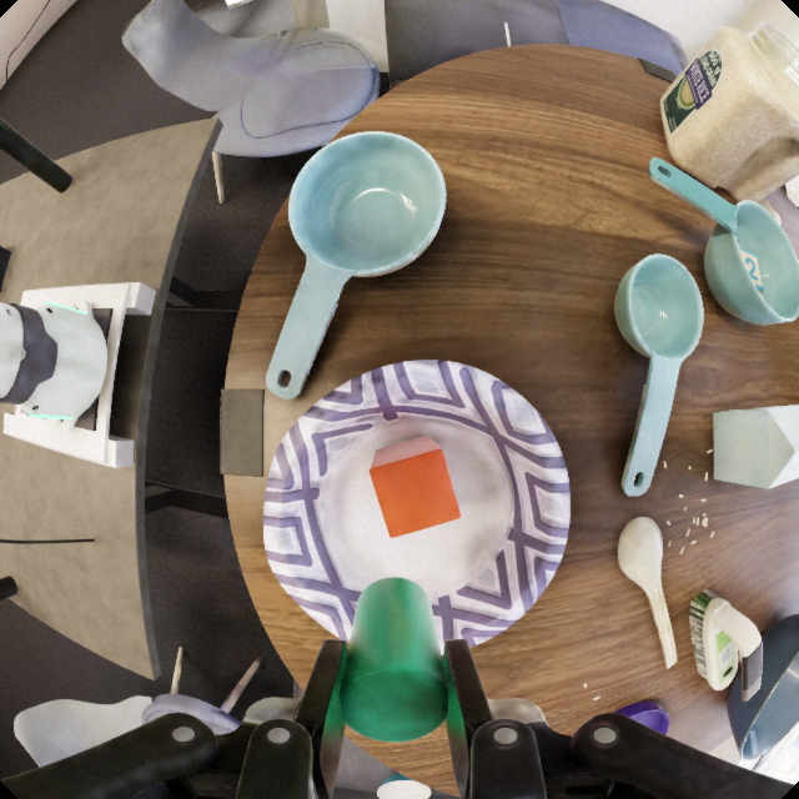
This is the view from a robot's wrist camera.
left shift needed to align gripper with the white box at pixel (773,462)? (yes/no) no
The small teal measuring cup at pixel (664,285): how do the jaws need to move on all three axes to get there? 173 millimeters to the right, then 158 millimeters up, then 94 millimeters forward
How far left or right, up or down, and forward or back must the fingertips move to reach the teal measuring cup at pixel (336,200)? 36 millimeters to the left, then 204 millimeters up, then 99 millimeters forward
What advance is still needed to bring the fingertips level with the white box at pixel (773,462)? ~54 millimeters
How far should the fingers shift up or down, in the wrist frame, to be in line with the white box at pixel (773,462)? 43 millimeters up
